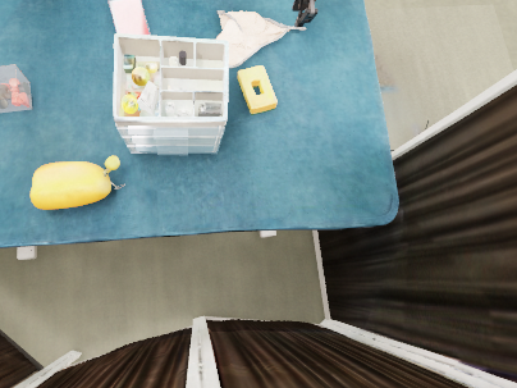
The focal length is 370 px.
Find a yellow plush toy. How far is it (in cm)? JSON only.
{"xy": [71, 177], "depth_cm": 78.0}
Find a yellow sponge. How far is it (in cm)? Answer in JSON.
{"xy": [255, 76], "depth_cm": 92.6}
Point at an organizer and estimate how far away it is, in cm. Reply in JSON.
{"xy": [150, 138], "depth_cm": 78.2}
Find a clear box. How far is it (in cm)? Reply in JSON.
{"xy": [10, 94], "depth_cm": 82.9}
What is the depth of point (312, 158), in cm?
91.8
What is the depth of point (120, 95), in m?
0.727
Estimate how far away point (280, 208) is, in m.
0.883
